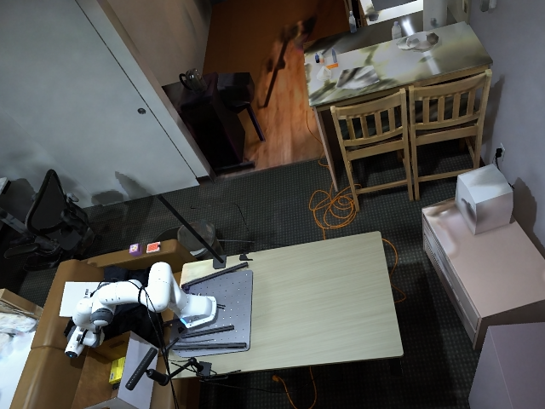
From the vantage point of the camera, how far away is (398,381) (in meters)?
2.43

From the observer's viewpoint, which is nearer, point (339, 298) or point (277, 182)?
point (339, 298)

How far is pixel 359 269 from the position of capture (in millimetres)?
2111

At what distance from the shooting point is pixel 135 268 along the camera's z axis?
2.85 meters

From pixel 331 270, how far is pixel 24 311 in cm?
200.1

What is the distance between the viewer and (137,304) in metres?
2.61

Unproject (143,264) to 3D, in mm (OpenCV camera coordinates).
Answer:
(-899, 420, 2812)

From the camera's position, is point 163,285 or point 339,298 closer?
point 163,285

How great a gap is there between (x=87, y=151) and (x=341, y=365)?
286.3 centimetres

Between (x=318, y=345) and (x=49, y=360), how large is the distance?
5.085ft

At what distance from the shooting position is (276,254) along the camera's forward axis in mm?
2337

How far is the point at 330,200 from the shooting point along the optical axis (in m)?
3.43

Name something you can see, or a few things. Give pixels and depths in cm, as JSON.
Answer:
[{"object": "office chair", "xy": [56, 235], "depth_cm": 319.7}, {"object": "bar chair", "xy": [347, 142], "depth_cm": 274.6}]

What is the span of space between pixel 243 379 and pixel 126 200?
237.4 cm

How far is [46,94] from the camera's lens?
3227mm

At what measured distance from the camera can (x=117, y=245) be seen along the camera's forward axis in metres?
3.91

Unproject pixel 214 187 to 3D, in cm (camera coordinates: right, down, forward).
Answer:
(-57.8, -16.5, 398.6)

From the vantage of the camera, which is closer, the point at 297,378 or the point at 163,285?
the point at 163,285
